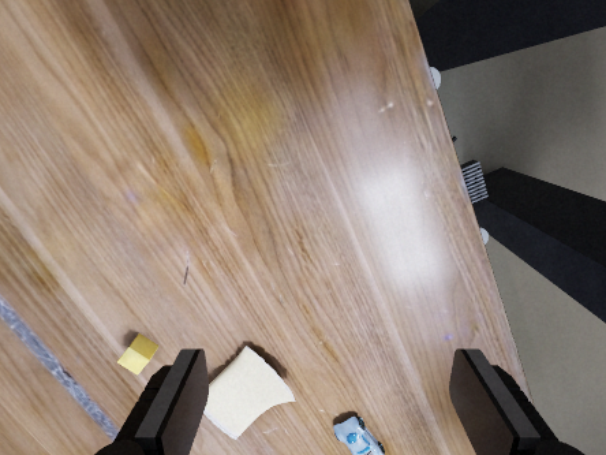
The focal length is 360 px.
Determine the distance from the point at [407, 452] to the toy car at [354, 435]. (in mm)
87
Please report the distance between the lens and the toy car at [354, 435]. (in mm)
398
In this picture, how far from the camera is the yellow block at [135, 353], in mm?
368
What's the as-the-crow-flies distance from the yellow block at [135, 353] to the point at [492, 22], in mm?
721
Is it the point at [93, 187] or the point at [407, 452] that's closer to the camera?
point at [93, 187]
Give me the range from the camera to the point at [492, 22]. (in mm)
617
Distance from camera to the point at [425, 2]: does it exceed 700 mm? Yes or no?
yes
Given 200 mm, is the point at [231, 308] nearer the camera than that? Yes or no?
no
